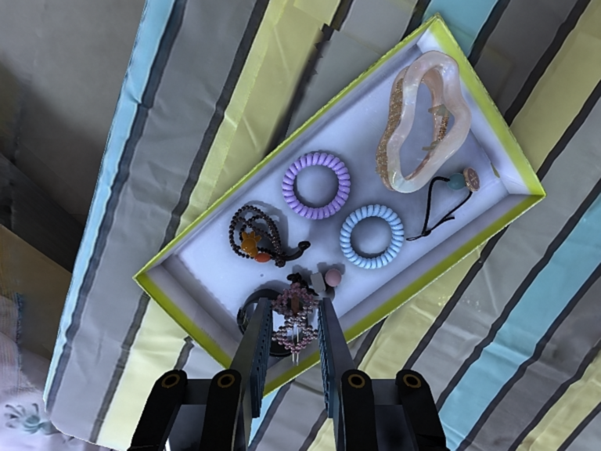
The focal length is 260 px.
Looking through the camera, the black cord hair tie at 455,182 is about 0.208 m away.
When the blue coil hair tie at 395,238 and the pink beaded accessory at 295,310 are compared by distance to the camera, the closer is the pink beaded accessory.
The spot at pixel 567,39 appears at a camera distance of 0.198 m.
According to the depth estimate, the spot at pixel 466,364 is 0.268 m from the camera.
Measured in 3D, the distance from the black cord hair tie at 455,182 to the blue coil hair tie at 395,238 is 0.064 m.
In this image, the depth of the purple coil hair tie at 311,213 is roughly 0.216 m.
